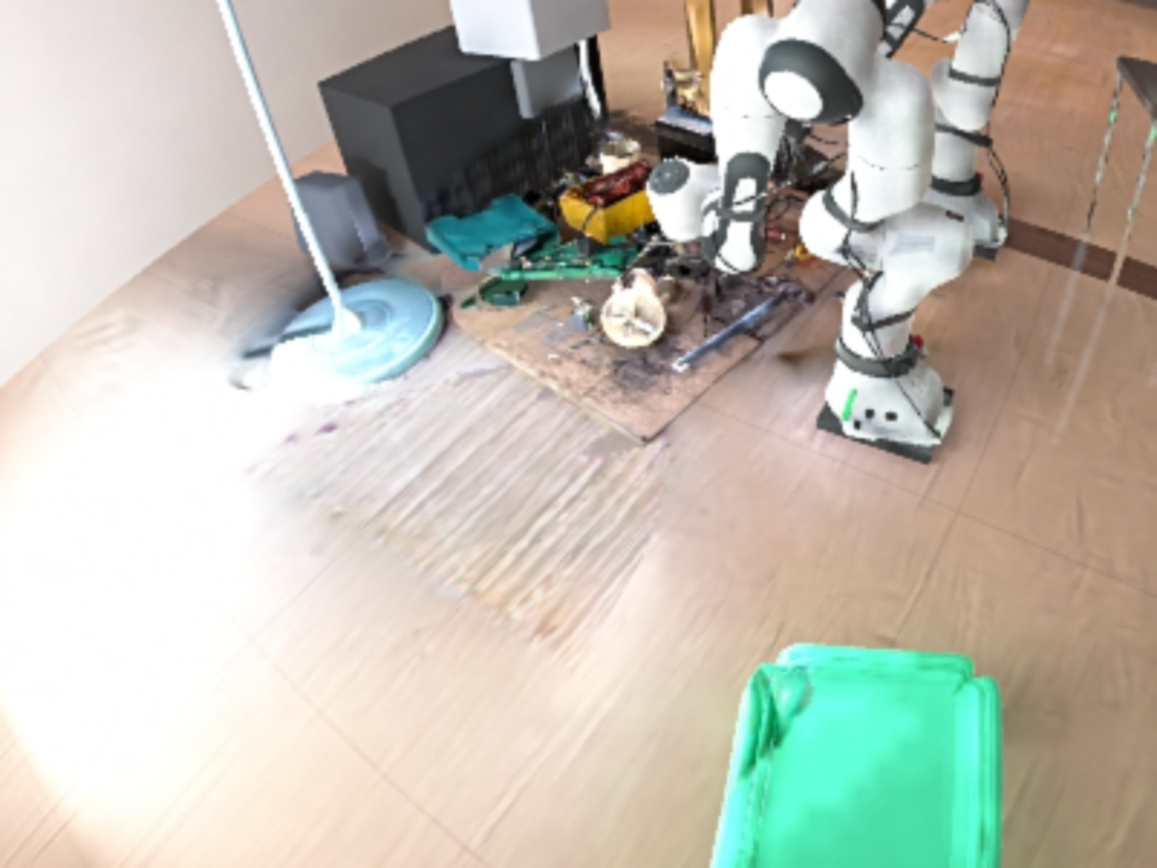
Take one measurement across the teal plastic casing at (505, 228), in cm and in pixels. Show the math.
Real span ≈ 24.7 cm
Edges: (441, 251), (543, 216)
Span in pixels = √((543 − 441)² + (251 − 216)²) = 108 px
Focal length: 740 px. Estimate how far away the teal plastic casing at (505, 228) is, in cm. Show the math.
Distance from the camera = focal length × real span / span in pixels = 740 × 24.7 / 108 = 169.2 cm
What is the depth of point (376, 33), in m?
2.564
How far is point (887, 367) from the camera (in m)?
1.055
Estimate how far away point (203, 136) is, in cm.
211.4
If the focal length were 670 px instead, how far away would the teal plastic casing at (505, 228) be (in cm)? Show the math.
Distance from the camera = focal length × real span / span in pixels = 670 × 24.7 / 108 = 153.2 cm
